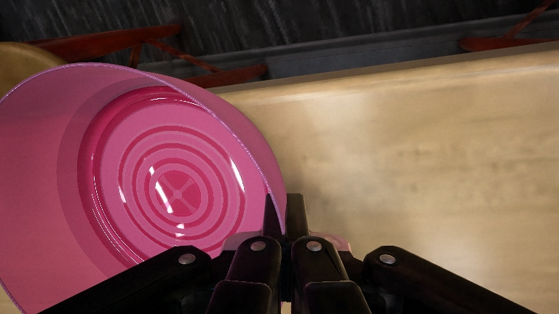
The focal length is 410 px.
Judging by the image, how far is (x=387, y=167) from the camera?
15.6 centimetres

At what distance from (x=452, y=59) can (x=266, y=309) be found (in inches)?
4.74

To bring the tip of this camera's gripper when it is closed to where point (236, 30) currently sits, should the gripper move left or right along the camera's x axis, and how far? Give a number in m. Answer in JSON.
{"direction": "left", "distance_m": 0.120}

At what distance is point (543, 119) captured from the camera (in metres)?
0.138

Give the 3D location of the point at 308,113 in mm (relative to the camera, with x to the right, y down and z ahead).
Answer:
(11, -17, 157)

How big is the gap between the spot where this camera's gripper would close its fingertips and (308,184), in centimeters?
1.9

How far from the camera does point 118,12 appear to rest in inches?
47.62

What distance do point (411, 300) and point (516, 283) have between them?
76 millimetres

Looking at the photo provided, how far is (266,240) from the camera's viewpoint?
110 mm

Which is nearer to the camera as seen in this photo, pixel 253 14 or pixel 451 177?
pixel 451 177

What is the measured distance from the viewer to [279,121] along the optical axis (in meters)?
0.161

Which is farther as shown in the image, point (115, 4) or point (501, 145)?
point (115, 4)

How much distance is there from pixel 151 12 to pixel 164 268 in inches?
48.09

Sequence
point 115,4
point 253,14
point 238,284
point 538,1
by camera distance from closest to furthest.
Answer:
point 238,284 < point 538,1 < point 253,14 < point 115,4

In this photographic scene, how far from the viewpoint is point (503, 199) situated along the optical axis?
0.149 m

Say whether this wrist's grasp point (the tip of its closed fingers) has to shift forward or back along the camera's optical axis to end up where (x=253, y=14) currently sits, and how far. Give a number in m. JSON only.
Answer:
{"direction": "forward", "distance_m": 0.953}

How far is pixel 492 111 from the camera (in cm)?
14.1

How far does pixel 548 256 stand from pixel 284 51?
102.1 centimetres

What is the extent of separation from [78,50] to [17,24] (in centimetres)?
75.5

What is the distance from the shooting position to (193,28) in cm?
116.5

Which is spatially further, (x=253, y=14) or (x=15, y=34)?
(x=15, y=34)

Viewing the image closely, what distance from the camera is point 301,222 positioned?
127 millimetres

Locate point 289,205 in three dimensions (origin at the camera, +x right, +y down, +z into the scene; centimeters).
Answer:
(0.3, 1.7, 13.9)

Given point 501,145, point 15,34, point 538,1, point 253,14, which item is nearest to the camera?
point 501,145

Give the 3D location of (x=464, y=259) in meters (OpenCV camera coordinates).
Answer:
(0.072, 0.040, 0.160)

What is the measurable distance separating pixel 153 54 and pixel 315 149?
1174mm

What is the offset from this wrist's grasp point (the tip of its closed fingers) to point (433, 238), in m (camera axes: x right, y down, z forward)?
(0.059, 0.010, 0.005)
